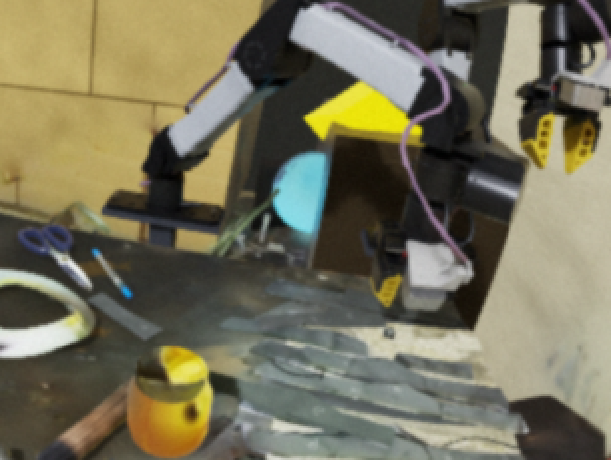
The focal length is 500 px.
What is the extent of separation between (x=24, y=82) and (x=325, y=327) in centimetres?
97.8

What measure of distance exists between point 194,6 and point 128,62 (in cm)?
20.8

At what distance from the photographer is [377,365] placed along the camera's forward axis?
58.0 centimetres

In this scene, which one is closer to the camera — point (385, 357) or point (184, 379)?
point (184, 379)

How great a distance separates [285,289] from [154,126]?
0.62 m

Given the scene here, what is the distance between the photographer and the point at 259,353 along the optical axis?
0.57 meters

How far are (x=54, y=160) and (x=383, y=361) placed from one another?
1.00 meters

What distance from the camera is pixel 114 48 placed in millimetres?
1051

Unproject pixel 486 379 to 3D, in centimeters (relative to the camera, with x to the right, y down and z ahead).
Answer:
(22.9, 19.1, 58.9)

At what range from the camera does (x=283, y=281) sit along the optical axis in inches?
29.29

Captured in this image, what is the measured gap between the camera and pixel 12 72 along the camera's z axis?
41.92 inches

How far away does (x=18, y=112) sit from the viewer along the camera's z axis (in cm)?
111.1

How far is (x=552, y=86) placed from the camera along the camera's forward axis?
1.715ft

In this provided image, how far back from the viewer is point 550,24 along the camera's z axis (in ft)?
1.75

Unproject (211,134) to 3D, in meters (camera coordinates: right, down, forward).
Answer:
(-0.139, -0.142, 0.724)

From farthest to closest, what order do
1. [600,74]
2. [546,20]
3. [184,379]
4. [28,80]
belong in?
[28,80] → [546,20] → [600,74] → [184,379]
